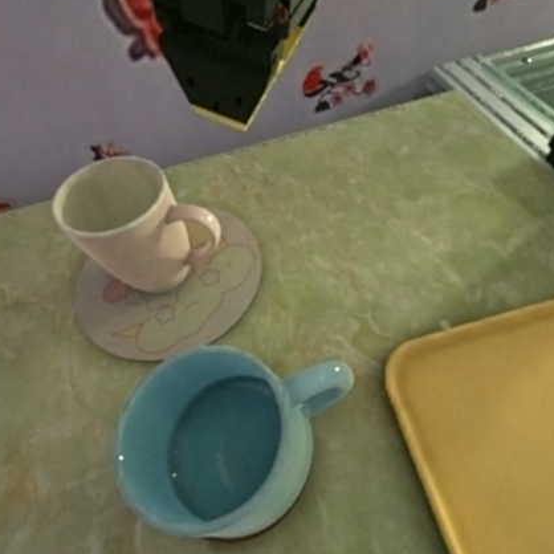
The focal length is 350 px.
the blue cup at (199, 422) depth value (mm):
257
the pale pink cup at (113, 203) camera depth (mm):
312
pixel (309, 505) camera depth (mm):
235
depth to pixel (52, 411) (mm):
291
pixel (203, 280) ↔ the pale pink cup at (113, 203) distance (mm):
100
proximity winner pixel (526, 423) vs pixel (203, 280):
pixel (526, 423)
